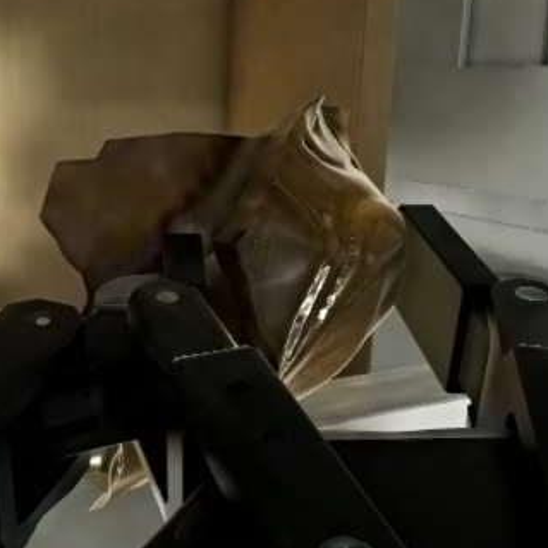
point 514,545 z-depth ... 86mm
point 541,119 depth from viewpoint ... 465mm
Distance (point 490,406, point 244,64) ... 319mm
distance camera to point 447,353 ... 144mm
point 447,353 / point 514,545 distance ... 60mm
